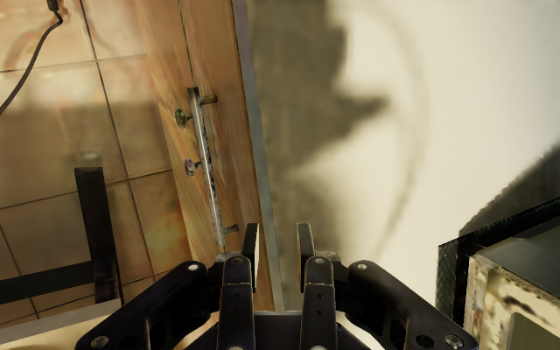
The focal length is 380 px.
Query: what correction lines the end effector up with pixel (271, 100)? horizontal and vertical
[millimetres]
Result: 6 mm left / 63 mm up
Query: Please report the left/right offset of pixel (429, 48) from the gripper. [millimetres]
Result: 137 mm right
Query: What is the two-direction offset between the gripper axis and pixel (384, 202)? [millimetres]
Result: 105 mm right / 46 mm down
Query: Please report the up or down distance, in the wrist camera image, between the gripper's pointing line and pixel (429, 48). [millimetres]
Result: 99 mm up
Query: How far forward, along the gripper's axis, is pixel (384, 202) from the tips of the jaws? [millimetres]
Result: 153 mm
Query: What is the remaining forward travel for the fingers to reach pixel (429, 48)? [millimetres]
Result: 171 mm
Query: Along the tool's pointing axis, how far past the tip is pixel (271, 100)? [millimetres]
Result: 106 mm
